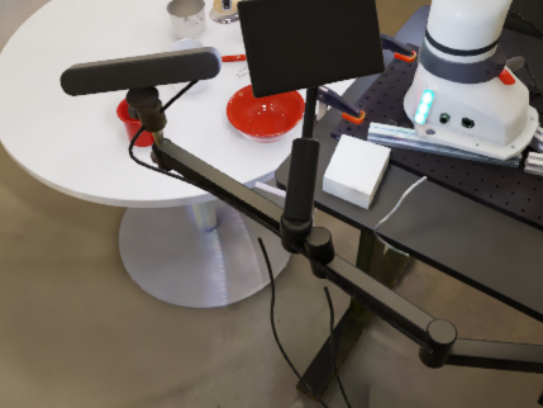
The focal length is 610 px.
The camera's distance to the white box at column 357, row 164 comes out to 1.0 metres.
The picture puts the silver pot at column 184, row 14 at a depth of 1.6 metres.
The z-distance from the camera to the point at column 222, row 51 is 1.5 metres.
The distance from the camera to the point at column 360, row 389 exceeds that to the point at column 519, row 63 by 0.6 metres.
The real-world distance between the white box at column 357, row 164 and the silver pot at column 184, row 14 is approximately 0.8 metres.
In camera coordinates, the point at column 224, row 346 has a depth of 1.8 metres.
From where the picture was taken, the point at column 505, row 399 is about 1.7 metres away.
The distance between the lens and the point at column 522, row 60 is 1.1 metres.
